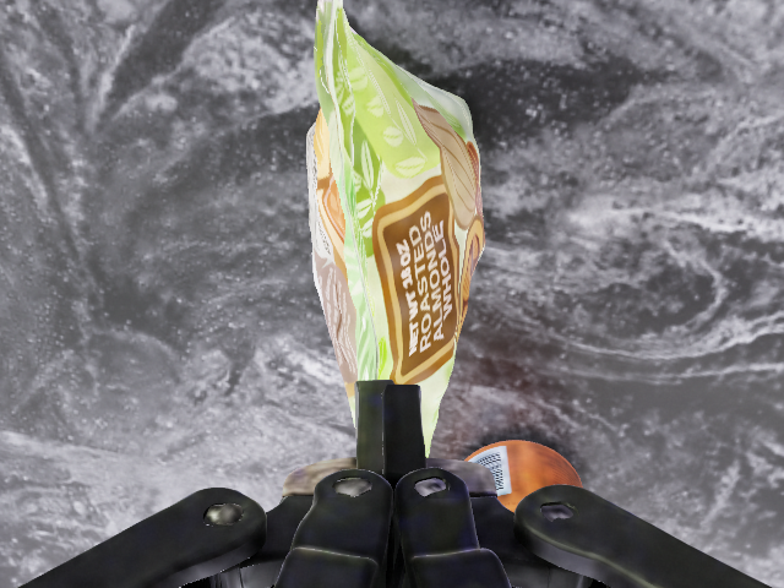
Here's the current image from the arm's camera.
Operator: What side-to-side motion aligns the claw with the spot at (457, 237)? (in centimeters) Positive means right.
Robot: +2.2
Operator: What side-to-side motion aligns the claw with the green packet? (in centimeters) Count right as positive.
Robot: -0.4
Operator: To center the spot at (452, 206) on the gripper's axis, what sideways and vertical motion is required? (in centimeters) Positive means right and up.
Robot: +2.0, +1.9
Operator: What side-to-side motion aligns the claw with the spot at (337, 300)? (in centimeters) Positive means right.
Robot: -1.7
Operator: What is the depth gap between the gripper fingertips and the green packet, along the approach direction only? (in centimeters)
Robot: 7.4
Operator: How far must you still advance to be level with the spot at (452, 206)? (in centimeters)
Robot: 10.9
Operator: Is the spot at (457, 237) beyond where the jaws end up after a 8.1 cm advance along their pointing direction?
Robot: Yep.
